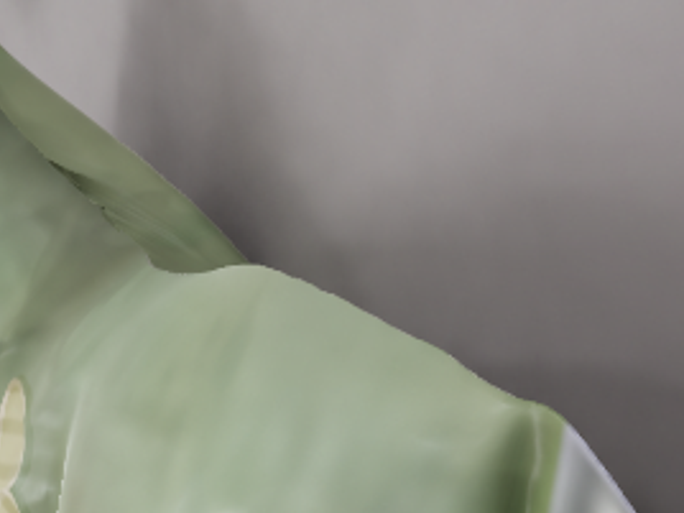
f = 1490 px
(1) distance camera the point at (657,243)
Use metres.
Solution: 0.151
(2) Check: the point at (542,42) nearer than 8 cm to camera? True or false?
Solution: false
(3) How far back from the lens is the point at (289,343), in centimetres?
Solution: 13.4
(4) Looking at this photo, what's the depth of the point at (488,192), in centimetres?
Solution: 17.4
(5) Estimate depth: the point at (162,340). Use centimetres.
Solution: 15.4
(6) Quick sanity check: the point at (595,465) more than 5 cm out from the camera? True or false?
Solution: true
